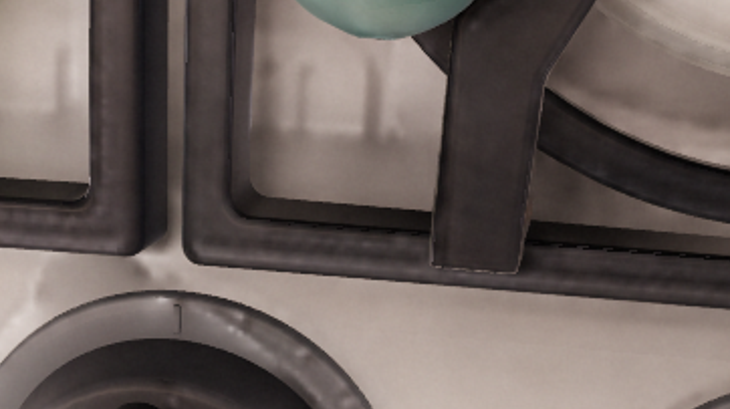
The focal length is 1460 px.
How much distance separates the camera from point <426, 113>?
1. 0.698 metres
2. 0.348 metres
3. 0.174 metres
3
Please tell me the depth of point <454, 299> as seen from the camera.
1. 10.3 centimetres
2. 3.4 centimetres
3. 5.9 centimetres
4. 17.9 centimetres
4
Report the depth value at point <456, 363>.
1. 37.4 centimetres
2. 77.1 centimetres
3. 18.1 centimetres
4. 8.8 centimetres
3
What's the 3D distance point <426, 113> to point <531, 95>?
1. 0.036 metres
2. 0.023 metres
2
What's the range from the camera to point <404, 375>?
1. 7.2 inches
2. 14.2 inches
1
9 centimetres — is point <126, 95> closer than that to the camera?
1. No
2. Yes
1
